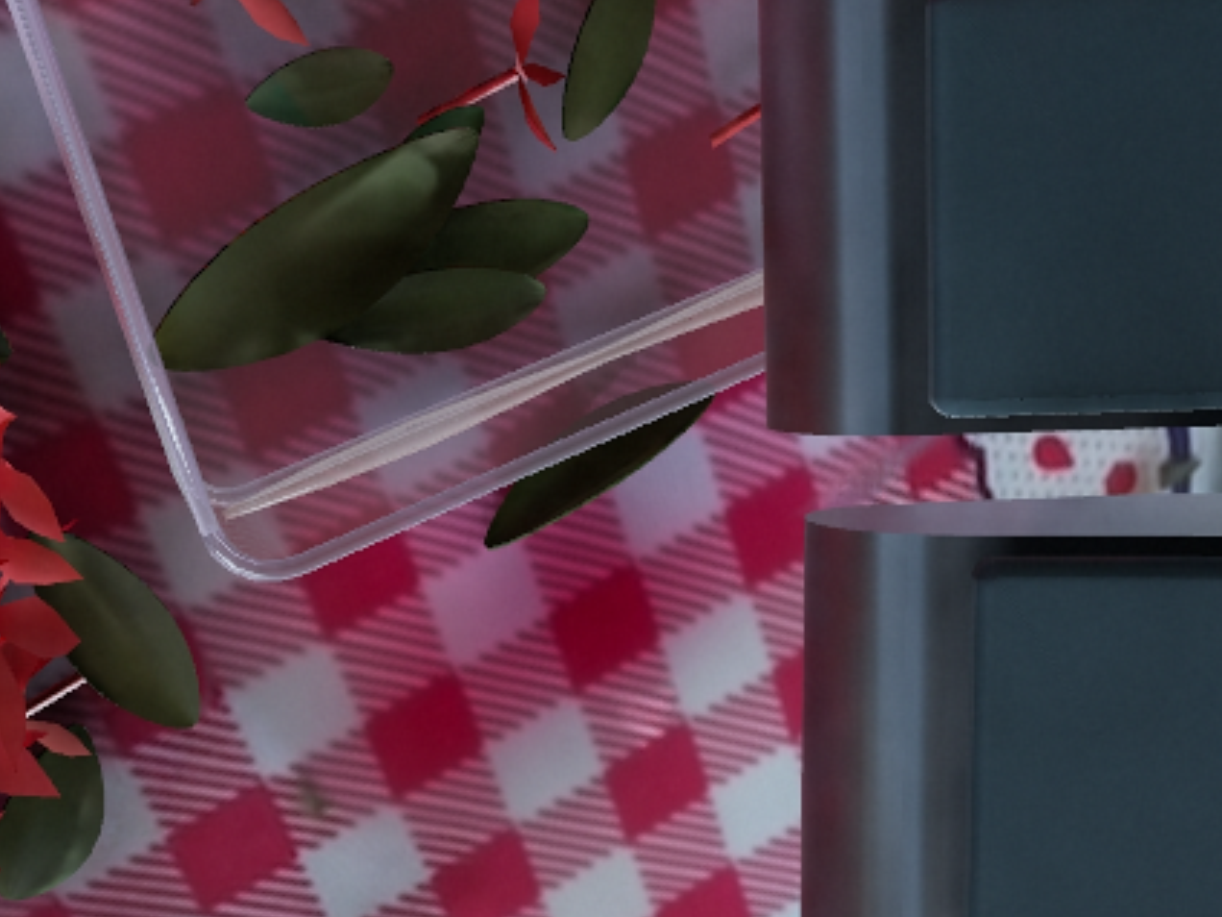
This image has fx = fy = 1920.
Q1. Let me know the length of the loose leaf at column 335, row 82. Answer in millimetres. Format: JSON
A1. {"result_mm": 12}

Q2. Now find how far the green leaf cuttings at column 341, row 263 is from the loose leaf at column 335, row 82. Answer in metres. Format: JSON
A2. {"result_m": 0.015}

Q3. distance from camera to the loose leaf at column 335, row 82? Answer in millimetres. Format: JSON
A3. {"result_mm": 160}

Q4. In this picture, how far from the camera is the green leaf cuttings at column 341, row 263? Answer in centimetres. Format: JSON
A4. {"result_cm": 15.8}

